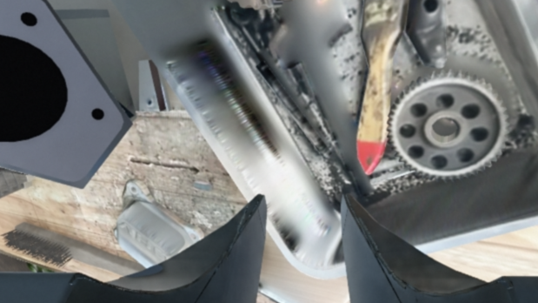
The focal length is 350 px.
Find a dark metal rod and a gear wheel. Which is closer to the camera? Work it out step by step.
Dark metal rod: at (315, 143), depth ~ 26.4 cm
Gear wheel: at (447, 162), depth ~ 22.8 cm
Comparison: 22.8 < 26.4
Closer: gear wheel
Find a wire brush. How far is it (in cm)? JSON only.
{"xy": [43, 244], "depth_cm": 46.5}
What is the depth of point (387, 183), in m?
0.264
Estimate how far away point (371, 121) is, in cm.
23.8
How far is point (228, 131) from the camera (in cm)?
25.8
